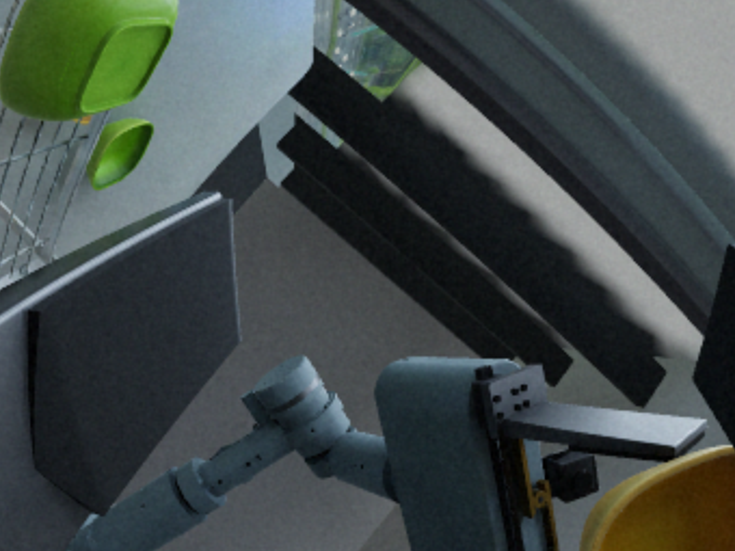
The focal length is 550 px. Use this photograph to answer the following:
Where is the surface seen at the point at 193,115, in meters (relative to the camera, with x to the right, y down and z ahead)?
(-0.270, -0.245, 0.792)

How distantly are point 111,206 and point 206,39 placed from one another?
28.6 centimetres

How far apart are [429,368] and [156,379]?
0.750ft

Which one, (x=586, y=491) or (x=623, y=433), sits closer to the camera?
(x=623, y=433)

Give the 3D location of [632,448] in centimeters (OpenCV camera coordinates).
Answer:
(9.8, 6.4, 18.1)

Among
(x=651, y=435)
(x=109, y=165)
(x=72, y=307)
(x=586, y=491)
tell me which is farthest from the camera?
(x=109, y=165)

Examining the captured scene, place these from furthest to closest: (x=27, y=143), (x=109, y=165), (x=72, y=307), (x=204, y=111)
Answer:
(x=204, y=111) → (x=109, y=165) → (x=27, y=143) → (x=72, y=307)

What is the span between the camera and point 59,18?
0.18 metres

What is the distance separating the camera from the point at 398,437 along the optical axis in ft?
1.00

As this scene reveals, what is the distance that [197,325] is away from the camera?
0.284ft

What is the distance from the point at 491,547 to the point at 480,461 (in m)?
0.05

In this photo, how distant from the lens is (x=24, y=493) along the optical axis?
4.8 centimetres

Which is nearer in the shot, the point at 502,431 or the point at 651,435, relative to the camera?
the point at 651,435

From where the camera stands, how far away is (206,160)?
0.99 metres

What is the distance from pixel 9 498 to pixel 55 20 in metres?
0.21

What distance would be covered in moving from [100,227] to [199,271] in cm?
79.5

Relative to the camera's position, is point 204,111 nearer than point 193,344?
No

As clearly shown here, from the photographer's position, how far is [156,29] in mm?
230

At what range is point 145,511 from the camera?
40.1 cm

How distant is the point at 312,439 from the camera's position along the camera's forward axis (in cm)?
41.3

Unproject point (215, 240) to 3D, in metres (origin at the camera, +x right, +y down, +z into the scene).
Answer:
(-0.026, -0.006, 0.091)

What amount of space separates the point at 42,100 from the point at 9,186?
0.37m

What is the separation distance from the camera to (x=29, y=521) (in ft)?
0.16
